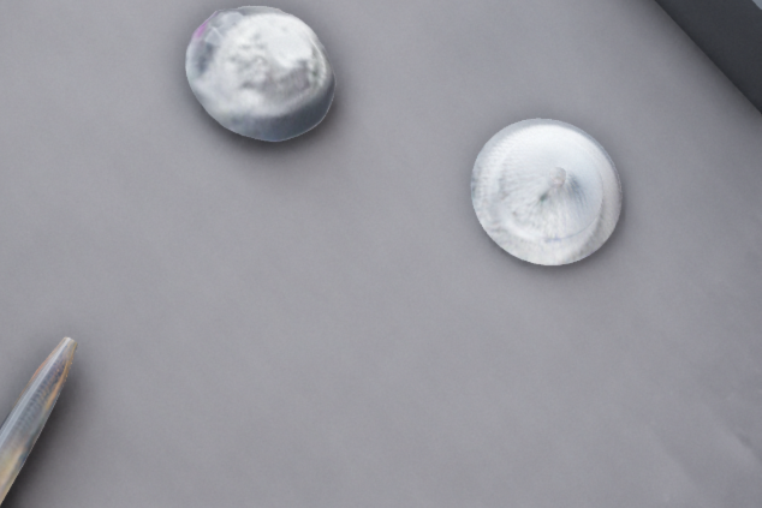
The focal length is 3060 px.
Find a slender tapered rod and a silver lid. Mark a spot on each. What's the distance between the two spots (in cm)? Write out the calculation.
Slender tapered rod: at (43, 389), depth ≈ 56.7 cm
Silver lid: at (564, 213), depth ≈ 59.4 cm
Offset in the image plane ≈ 10.4 cm
Depth offset = 59.4 - 56.7 = 2.7 cm
Distance = √(offset in the image plane² + depth offset²) = √(10.4² + 2.7²) = 10.7 cm
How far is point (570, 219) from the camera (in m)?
0.594
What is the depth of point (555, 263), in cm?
59.6
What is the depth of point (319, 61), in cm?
59.5
